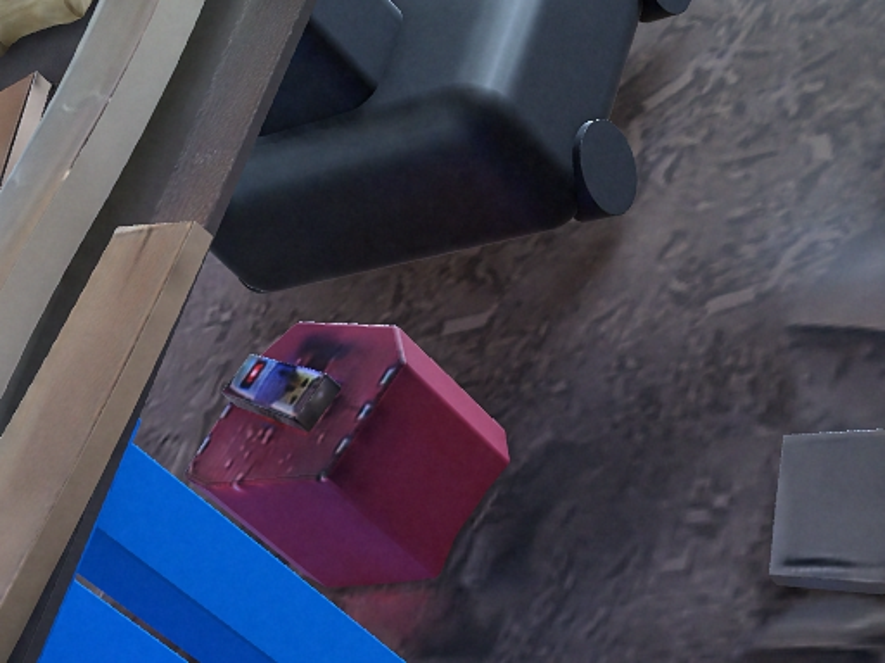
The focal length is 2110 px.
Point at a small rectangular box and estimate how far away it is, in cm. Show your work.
Location: (268, 391)
Edge pixels: (271, 418), (291, 364)
Size in the image = √((291 − 271)² + (418 − 364)²) = 58 px
True size ≈ 5.4 cm
Distance = focal length × true size / size in the image = 2110 × 5.4 / 58 = 196.4 cm
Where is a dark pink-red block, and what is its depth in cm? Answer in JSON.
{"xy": [318, 505], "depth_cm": 194.7}
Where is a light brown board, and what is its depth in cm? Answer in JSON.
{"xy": [61, 439], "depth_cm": 107.2}
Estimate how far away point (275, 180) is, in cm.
219.7
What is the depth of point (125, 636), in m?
1.47
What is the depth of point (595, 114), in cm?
216.0
